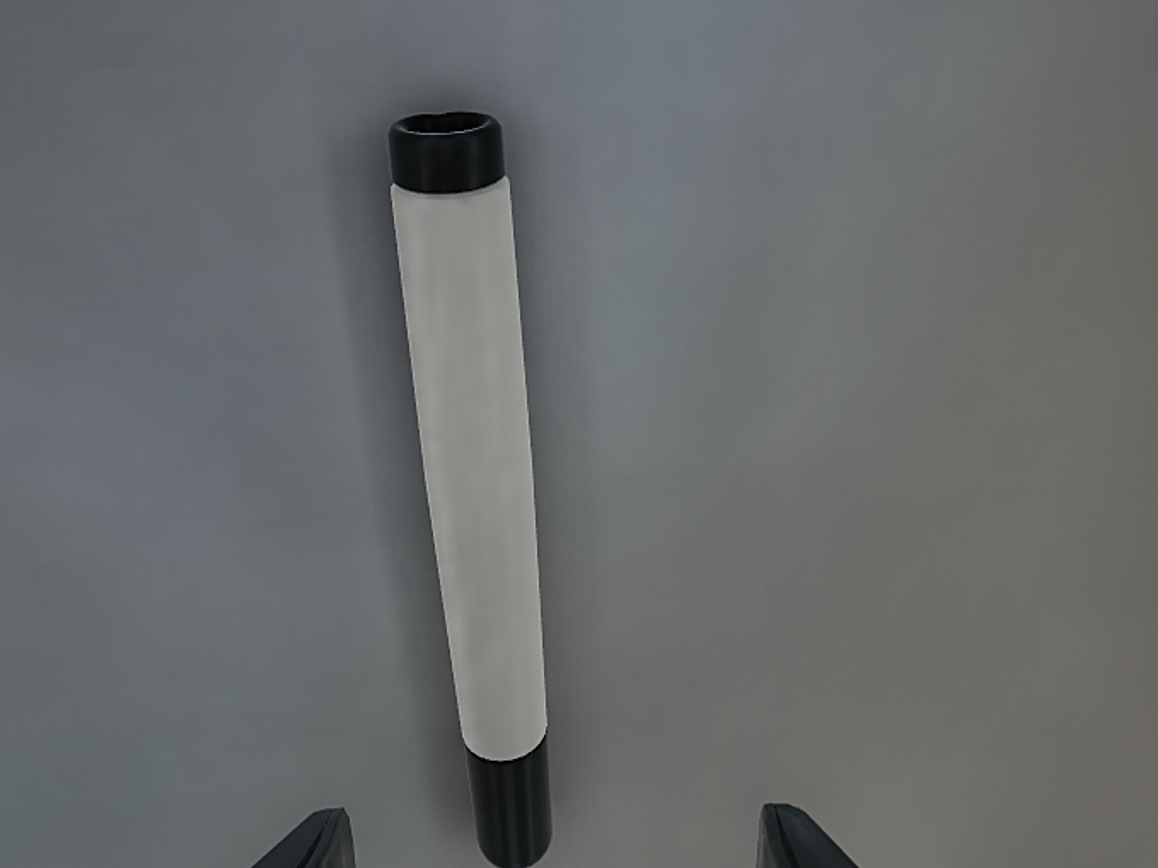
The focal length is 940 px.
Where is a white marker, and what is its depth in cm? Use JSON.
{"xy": [434, 202], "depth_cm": 8.0}
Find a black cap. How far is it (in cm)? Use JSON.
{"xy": [524, 798], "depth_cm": 12.0}
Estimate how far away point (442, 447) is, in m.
0.093
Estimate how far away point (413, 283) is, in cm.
8.5
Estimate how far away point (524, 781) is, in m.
0.118
